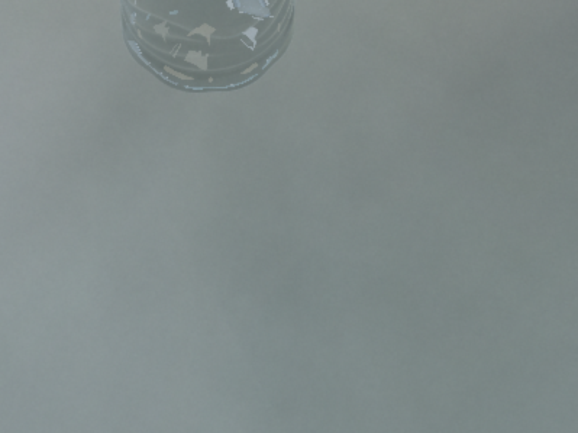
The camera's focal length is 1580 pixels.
Camera distance of the clear bottle at (183, 6)?
Answer:
It's 47.1 centimeters away.
How far away from the viewer does pixel (161, 401) sit?
Answer:
48.6 centimeters or so.
Please verify whether the lens is less than 80 centimeters from pixel (458, 149).
Answer:
yes
what depth is pixel (34, 390) at
Answer:
Somewhere near 48.7 centimeters.
